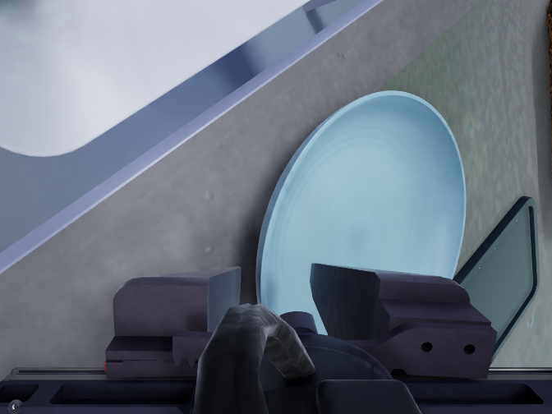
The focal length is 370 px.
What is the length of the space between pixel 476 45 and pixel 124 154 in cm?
77.6

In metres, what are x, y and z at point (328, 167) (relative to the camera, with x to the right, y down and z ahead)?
(0.034, -0.025, 0.235)

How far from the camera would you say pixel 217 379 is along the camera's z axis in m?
0.030

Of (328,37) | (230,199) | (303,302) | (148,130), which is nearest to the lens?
(230,199)

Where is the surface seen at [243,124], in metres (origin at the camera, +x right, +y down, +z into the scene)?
(-0.018, -0.045, 0.198)

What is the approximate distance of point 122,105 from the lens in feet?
0.500

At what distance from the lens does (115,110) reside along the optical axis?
151 mm

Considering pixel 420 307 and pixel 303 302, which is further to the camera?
pixel 303 302

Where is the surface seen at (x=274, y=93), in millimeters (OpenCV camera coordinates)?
(-1, -65, 206)

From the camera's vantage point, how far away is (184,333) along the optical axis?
0.333 feet

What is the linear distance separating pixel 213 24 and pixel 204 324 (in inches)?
5.31

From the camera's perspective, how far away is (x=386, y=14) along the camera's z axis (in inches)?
9.82

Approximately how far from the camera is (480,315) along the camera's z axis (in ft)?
0.362

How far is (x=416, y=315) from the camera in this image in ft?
0.349

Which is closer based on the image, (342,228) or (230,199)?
(230,199)

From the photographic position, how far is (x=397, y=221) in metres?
0.290

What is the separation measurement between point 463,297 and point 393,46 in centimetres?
20.3

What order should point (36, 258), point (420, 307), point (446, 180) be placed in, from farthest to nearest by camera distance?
1. point (446, 180)
2. point (36, 258)
3. point (420, 307)

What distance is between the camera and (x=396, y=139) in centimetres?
26.7

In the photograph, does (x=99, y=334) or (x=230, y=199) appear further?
(x=230, y=199)

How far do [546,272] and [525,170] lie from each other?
7.88 inches

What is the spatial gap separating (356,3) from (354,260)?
1.238 m

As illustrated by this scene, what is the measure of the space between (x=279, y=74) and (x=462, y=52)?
0.197 meters
